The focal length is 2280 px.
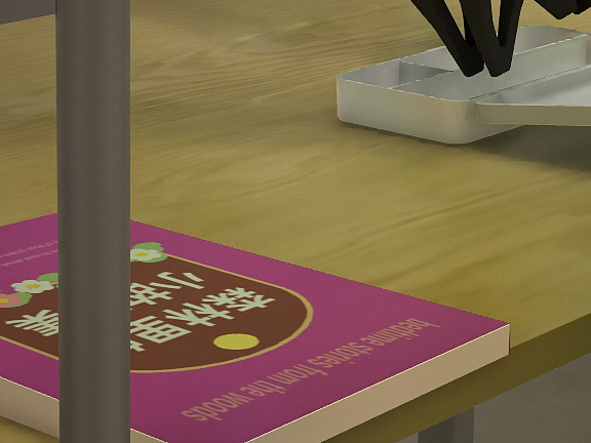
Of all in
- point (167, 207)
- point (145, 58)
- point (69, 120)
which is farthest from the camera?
point (145, 58)

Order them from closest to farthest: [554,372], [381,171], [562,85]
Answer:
[381,171], [562,85], [554,372]

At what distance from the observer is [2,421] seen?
2.653 ft

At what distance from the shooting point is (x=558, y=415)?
287.2cm

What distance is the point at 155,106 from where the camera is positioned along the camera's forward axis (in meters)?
1.270

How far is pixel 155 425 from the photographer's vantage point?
773 millimetres

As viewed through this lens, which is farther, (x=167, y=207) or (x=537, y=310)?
(x=167, y=207)

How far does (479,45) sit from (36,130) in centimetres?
23.9

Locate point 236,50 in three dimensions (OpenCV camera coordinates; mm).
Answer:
(-37, -106, 1414)

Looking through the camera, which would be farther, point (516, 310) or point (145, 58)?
point (145, 58)

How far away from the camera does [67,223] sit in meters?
0.619

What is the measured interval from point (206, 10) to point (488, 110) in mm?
404

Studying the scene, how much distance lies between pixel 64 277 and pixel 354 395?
8.15 inches

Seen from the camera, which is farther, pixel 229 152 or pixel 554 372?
pixel 554 372

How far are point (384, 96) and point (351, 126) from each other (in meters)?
0.030

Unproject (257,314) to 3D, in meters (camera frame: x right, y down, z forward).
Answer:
(-0.015, 0.036, 0.886)

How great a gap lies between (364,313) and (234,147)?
310mm

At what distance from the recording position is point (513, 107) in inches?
45.77

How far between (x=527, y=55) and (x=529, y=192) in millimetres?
218

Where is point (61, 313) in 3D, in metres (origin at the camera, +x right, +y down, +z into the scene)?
(-0.065, 0.025, 0.629)

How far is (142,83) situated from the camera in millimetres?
1323

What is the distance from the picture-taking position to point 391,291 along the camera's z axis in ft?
3.013

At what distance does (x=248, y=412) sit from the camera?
78.6 centimetres
